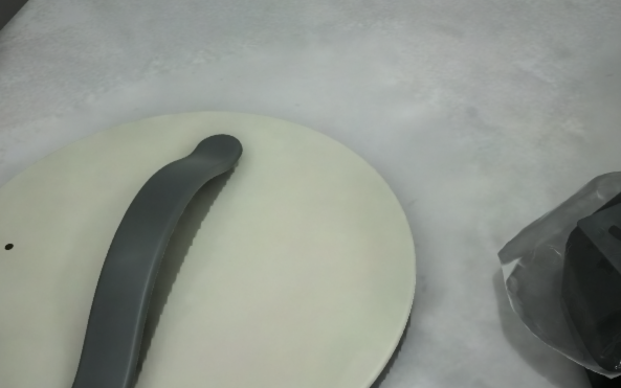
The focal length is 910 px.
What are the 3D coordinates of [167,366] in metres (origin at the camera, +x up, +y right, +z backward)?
(-0.064, -0.053, -0.334)

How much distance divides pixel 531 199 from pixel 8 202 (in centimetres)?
23.4

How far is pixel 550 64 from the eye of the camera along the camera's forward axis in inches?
18.87

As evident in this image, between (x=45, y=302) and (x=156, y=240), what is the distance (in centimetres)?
5.9

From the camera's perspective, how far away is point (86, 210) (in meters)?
0.399

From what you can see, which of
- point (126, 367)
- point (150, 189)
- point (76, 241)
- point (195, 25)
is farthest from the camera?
point (195, 25)

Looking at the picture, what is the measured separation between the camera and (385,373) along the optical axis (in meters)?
0.342

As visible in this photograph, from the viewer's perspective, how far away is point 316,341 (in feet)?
1.103

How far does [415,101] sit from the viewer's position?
1.528 feet

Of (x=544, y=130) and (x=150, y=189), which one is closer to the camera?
(x=150, y=189)

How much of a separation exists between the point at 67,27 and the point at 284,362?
12.15 inches

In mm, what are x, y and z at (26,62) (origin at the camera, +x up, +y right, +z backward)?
(77, -165, -529)

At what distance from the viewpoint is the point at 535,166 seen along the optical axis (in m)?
0.421

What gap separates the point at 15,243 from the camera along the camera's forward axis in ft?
1.277

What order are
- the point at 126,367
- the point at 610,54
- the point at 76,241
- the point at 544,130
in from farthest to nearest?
the point at 610,54 → the point at 544,130 → the point at 76,241 → the point at 126,367

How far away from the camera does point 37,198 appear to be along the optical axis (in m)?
0.409

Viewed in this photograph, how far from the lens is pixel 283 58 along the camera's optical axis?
1.664ft

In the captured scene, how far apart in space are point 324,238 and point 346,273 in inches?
0.84

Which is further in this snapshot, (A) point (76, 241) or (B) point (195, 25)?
(B) point (195, 25)

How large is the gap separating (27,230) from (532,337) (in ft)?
0.708

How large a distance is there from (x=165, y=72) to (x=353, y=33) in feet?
0.355

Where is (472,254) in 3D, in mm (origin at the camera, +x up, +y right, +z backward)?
(-26, 68, -383)

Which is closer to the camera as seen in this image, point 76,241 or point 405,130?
point 76,241
